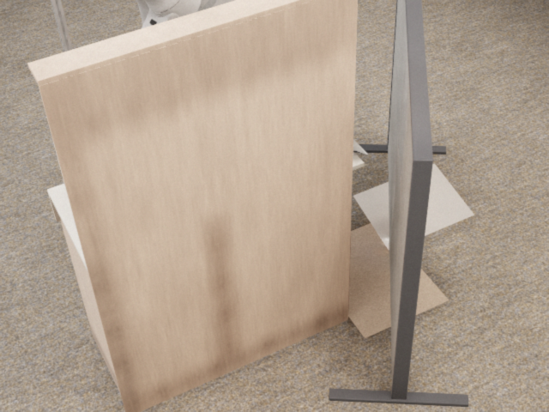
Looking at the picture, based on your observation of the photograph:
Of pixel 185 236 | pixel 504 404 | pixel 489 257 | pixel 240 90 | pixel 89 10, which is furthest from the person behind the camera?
pixel 89 10

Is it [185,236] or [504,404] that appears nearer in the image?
[185,236]

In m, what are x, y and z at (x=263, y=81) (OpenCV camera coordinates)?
(-0.020, -0.234, 1.709)

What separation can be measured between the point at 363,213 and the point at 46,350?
37.83 inches

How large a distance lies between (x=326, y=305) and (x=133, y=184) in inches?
28.82

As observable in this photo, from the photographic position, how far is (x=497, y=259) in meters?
2.478

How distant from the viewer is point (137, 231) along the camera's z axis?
1.794m

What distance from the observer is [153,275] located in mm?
1894

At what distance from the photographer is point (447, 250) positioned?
251.0cm

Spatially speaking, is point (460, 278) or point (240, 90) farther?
point (460, 278)

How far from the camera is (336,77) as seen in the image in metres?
1.792

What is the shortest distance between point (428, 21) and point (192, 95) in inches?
74.93

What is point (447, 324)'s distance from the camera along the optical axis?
2324 mm

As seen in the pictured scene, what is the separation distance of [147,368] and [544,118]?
1.571 metres

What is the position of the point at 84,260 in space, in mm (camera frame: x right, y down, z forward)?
(-381, 109, 1817)

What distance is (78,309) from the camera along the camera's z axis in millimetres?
2404

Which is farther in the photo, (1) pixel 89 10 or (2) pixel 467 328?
(1) pixel 89 10

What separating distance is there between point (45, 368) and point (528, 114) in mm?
1696

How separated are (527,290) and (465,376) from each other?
33.7 cm

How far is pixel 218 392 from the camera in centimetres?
219.8

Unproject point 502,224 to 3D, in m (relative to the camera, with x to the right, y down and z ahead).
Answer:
(0.647, 0.052, 2.575)

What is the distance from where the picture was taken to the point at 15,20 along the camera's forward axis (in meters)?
3.452

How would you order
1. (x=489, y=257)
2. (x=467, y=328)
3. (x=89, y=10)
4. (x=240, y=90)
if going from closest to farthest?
(x=240, y=90), (x=467, y=328), (x=489, y=257), (x=89, y=10)
